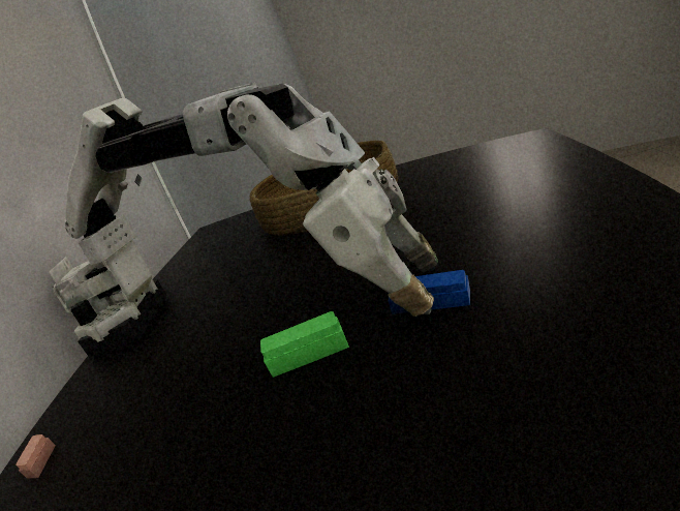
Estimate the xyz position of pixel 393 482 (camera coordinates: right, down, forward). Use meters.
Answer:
(0.026, 0.103, 0.160)

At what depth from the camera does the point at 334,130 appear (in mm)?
246

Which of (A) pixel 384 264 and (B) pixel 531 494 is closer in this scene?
(B) pixel 531 494

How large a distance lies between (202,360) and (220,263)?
8.30 inches

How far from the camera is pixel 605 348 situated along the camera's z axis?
7.11 inches

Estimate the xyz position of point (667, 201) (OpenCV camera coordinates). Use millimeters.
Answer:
(297, -54, 274)

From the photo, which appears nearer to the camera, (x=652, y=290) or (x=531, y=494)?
(x=531, y=494)

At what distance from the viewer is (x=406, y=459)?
0.554 feet

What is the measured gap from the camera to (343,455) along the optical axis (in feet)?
0.599

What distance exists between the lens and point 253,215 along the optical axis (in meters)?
0.647

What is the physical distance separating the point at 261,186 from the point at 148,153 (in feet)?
1.126

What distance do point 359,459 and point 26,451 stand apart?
277mm

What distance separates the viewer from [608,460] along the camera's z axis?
0.417 ft

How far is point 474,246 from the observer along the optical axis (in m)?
0.323

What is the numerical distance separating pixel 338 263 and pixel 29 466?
11.45 inches

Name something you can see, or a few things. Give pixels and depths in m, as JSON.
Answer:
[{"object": "green toy brick", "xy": [312, 346], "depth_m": 0.255}, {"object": "pink toy brick", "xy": [44, 447], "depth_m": 0.237}]

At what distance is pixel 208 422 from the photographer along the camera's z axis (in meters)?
0.234

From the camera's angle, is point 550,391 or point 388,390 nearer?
point 550,391
